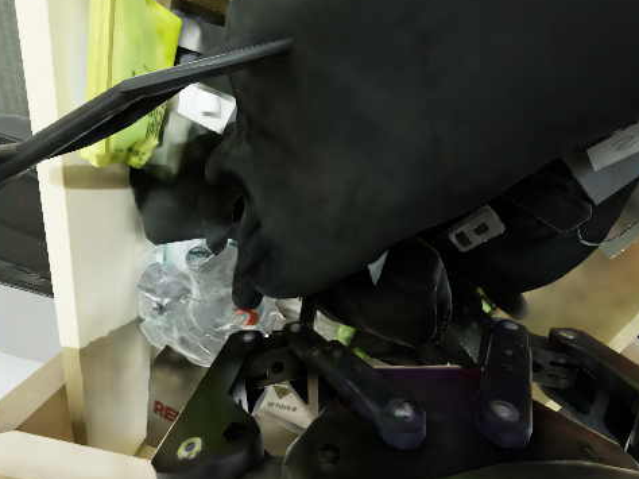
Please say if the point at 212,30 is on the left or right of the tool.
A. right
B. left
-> B
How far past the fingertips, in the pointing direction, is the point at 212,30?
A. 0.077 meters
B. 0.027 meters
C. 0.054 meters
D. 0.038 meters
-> B
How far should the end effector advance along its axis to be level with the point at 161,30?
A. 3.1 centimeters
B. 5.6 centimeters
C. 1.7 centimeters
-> C
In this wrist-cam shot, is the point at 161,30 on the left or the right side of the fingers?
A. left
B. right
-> A
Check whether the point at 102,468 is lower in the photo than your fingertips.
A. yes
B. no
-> A
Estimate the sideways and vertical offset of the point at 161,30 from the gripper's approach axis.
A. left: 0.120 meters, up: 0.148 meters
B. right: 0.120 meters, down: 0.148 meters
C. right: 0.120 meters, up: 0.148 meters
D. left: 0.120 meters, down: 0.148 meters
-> A
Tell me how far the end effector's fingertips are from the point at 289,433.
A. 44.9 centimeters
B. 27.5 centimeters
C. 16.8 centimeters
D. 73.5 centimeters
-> C
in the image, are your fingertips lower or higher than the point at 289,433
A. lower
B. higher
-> B
